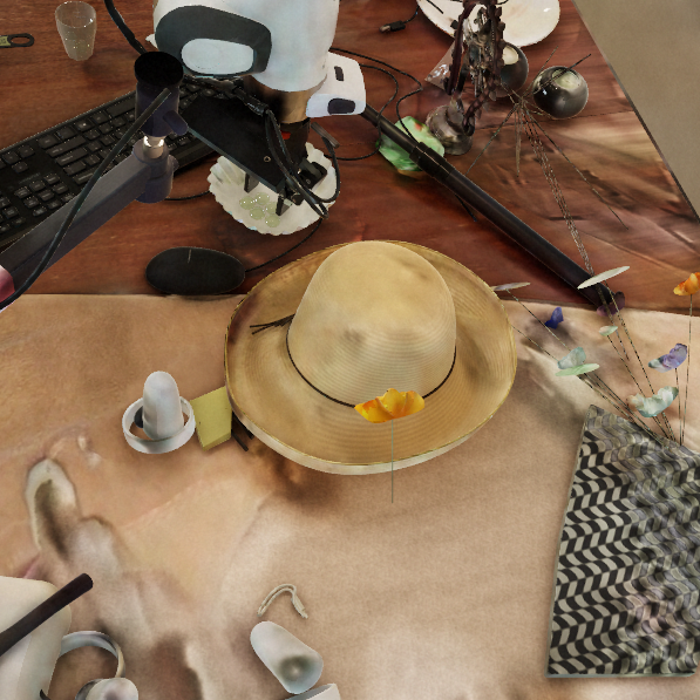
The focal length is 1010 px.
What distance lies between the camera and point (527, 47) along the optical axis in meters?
1.467

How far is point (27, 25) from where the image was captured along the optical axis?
134.5 centimetres

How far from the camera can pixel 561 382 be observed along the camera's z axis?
3.832 ft

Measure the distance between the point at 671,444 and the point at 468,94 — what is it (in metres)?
0.570

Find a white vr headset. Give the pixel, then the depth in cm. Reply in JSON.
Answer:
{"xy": [19, 646], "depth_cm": 84.9}

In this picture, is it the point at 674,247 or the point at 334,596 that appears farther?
the point at 674,247

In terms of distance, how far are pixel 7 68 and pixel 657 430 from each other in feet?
3.042

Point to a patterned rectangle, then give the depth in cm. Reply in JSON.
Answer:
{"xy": [620, 588], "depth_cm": 103.2}

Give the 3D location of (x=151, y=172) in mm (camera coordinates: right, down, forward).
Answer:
(-135, -121, 686)

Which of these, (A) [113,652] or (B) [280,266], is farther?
(B) [280,266]

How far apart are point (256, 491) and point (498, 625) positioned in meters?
0.279

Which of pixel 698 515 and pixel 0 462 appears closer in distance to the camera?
pixel 0 462

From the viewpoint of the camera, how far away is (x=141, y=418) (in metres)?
1.012

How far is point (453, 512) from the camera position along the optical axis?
1.063 meters

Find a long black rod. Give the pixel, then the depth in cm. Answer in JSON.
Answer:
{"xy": [436, 162], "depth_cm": 126.4}

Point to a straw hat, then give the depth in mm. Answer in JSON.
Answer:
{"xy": [285, 384], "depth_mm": 1047}

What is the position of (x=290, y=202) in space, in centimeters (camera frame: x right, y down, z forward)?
(-7.1, -17.6, 119.5)

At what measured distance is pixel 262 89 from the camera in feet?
3.378

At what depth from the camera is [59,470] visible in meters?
1.025

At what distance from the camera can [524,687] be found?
0.978m

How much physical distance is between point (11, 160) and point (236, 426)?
43.6cm

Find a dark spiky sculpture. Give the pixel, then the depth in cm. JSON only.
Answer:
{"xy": [460, 136], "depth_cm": 132.4}

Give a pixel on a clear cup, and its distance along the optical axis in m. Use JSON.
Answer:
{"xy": [79, 45], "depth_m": 1.295}
